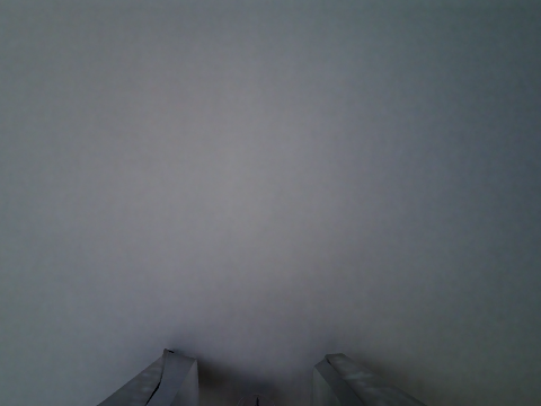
Tell me the distance from the viewpoint to the surface at [25, 85]. Give it in mm. Answer: 73 mm
Give the depth of the surface at [438, 78] relative to the camera. Give it in mm. Answer: 74 mm
Work out whether the surface at [389, 121] or the surface at [19, 378] is the more distant one. Answer: the surface at [19, 378]
What's the depth of the surface at [361, 100] in this frame in mm? Answer: 75 mm
how about the surface at [362, 332], is it farther than 45 mm from the camera
Return a boolean. Answer: true
From this vantage point, how far off is the surface at [56, 12] in mm? Answer: 68 mm
